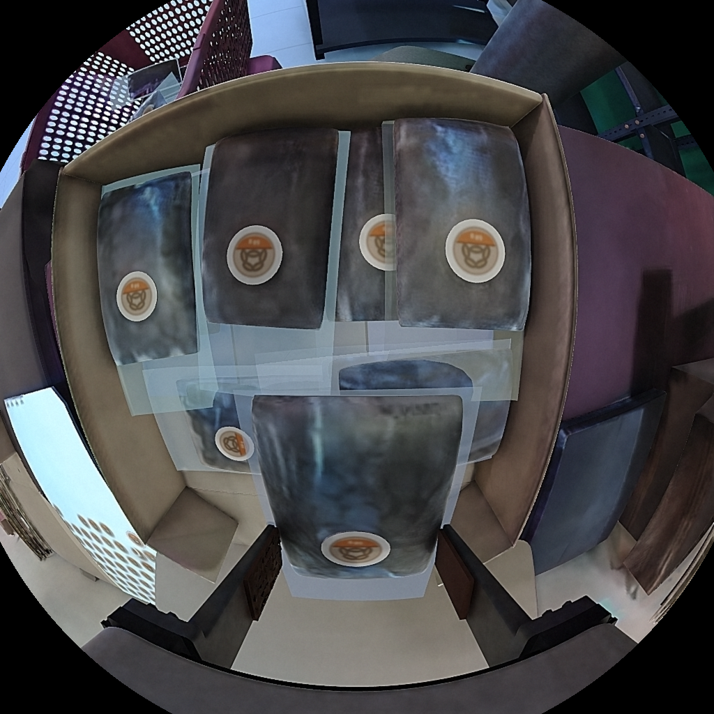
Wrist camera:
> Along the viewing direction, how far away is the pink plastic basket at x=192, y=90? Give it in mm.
155
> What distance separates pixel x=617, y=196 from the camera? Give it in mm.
169
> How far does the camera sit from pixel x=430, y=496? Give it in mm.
107
